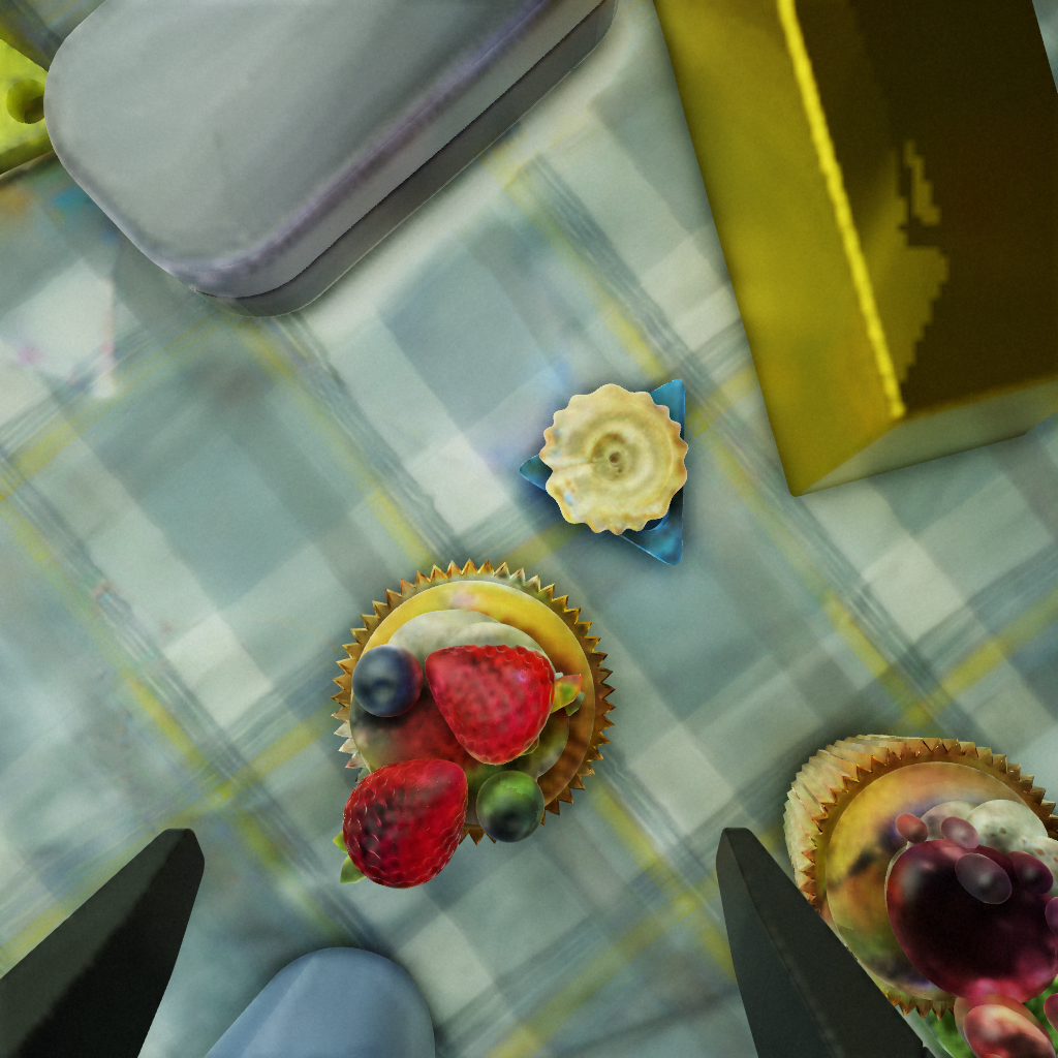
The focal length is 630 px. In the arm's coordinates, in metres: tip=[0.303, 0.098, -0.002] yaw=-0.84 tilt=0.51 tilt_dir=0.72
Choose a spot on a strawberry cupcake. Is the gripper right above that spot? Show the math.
Strawberry cupcake: at (505, 693)
Going straight down, the gripper lands at: (471, 785)
Offset right in the image: about 0.007 m
Offset up in the image: about 0.022 m
Image right, in the arm's axes = (cos(yaw), sin(yaw)) = (cos(-0.84), sin(-0.84)) = (0.667, -0.745)
Image up, in the arm's axes = (-sin(yaw), cos(yaw)) = (0.745, 0.667)
Move = offset right * image right + offset up * image up = 0.007 * (0.667, -0.745) + 0.022 * (0.745, 0.667) = (0.021, 0.009) m
Target = tip + move = (0.303, 0.098) + (0.021, 0.009) = (0.324, 0.107) m
Length of the move = sqrt(0.021^2 + 0.009^2) = 0.023 m
Lined up (within 0.02 m)? 0.023 >= 0.02, so no
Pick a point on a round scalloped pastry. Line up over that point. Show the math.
Round scalloped pastry: at (613, 426)
Going straight down, the gripper lands at: (471, 785)
Offset right in the image: about 0.035 m
Offset up in the image: about 0.081 m
Image right, in the arm's axes = (cos(yaw), sin(yaw)) = (cos(-0.84), sin(-0.84)) = (0.667, -0.745)
Image up, in the arm's axes = (-sin(yaw), cos(yaw)) = (0.745, 0.667)
Move = offset right * image right + offset up * image up = 0.035 * (0.667, -0.745) + 0.081 * (0.745, 0.667) = (0.084, 0.028) m
Target = tip + move = (0.303, 0.098) + (0.084, 0.028) = (0.387, 0.126) m
Length of the move = sqrt(0.084^2 + 0.028^2) = 0.089 m
Already lined up (within 0.02 m)? 0.089 >= 0.02, so no
